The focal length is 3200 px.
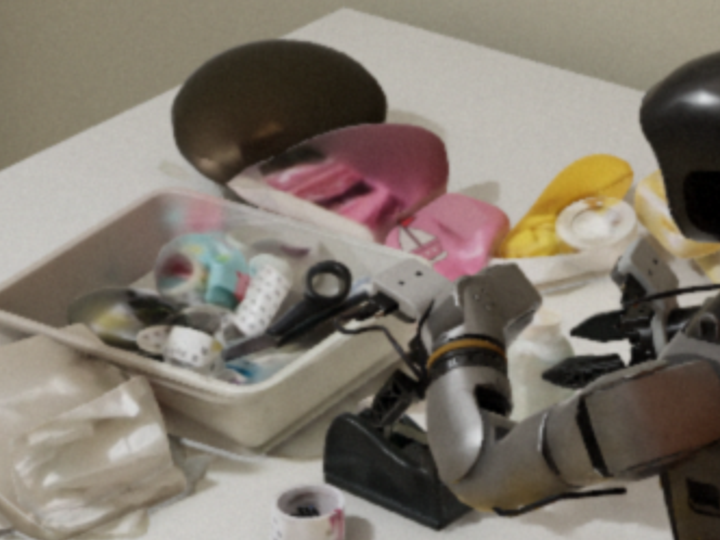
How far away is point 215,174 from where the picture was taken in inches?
128.45

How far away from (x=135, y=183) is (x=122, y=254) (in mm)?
281

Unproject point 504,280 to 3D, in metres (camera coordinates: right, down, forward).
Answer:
(0.116, 0.009, 2.569)

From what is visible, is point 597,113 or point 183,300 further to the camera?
point 597,113

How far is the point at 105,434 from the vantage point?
2.769 m

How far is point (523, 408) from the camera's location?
2845mm

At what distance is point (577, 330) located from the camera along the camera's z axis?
113.13 inches

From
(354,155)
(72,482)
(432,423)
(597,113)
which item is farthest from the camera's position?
(597,113)

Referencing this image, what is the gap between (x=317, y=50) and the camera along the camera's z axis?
3327 mm

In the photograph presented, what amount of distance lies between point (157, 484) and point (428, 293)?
31.6cm

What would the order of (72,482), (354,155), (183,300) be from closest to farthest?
(72,482) → (183,300) → (354,155)

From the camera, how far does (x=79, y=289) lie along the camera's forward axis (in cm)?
306.7

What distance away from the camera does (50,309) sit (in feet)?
9.970

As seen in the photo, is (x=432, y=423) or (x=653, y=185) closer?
(x=432, y=423)

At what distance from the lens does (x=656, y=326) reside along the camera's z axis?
9.080 ft

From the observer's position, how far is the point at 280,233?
3.083 metres

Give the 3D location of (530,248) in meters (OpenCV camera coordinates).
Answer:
(0.167, -0.021, 3.133)

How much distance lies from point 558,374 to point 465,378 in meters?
0.332

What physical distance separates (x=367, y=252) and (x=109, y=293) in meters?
0.247

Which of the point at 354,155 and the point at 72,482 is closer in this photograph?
the point at 72,482

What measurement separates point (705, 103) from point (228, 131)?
3.403 ft

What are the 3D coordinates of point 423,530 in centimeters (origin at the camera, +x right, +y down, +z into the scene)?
(5.4, 22.2, 272.7)

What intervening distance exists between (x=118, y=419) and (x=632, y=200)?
0.728m
